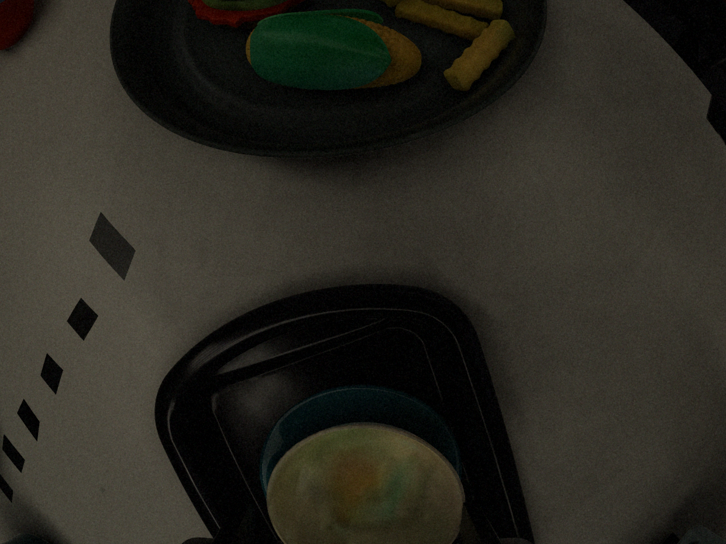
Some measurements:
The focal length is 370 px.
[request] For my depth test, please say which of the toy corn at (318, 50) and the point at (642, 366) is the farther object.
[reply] The point at (642, 366), it's more distant.
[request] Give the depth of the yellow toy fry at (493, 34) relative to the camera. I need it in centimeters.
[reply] It's about 15.8 cm away.
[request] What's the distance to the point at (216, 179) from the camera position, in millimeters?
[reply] It's about 180 mm away.
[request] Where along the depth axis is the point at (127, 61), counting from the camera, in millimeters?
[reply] Somewhere near 149 mm.
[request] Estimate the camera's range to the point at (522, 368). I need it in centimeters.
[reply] I'd say 17.8 cm.
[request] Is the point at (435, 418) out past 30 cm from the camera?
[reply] No.
